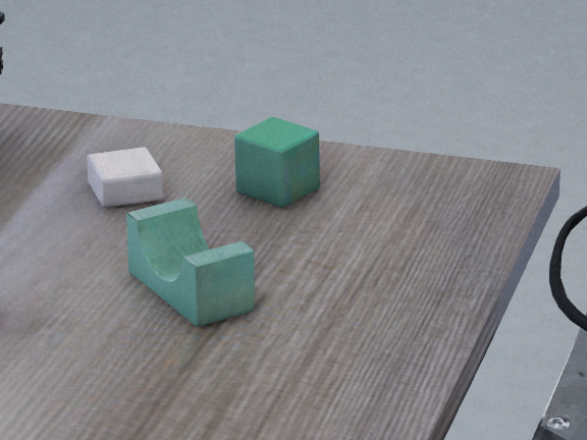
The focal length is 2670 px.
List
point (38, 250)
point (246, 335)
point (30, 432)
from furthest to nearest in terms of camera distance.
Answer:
1. point (38, 250)
2. point (246, 335)
3. point (30, 432)

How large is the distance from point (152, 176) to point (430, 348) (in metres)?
0.189

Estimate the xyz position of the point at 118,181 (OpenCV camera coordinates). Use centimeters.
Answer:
(-8.1, -1.8, 123.9)

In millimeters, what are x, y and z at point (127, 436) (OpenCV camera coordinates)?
(-65, 86, 1057)

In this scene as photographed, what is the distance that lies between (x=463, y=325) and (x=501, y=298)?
0.038 m

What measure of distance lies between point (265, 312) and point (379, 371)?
0.233ft

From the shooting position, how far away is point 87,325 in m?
1.141

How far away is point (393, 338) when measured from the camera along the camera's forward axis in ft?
3.704

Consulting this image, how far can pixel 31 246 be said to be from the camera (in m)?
1.209

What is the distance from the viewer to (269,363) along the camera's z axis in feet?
3.643

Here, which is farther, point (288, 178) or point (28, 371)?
point (288, 178)

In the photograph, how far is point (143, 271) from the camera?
46.08 inches

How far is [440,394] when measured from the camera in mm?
1086

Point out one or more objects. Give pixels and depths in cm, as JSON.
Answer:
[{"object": "green cube", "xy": [265, 166], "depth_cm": 123.9}, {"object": "white block", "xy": [135, 165], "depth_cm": 125.0}, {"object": "green curved arch block", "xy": [205, 285], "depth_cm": 113.1}]

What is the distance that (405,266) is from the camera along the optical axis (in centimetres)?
119.0

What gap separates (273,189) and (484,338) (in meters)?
0.150

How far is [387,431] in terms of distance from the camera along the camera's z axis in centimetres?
106.0

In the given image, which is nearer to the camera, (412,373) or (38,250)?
(412,373)
